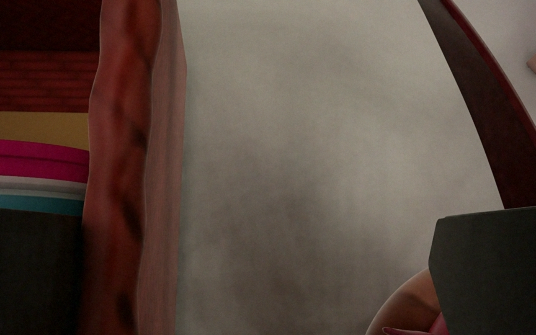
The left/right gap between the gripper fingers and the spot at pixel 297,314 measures 13 millimetres right.
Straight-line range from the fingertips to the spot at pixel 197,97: 186 millimetres.
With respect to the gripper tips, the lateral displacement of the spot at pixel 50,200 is 66 millimetres left.
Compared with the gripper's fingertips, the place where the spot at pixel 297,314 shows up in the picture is lower.
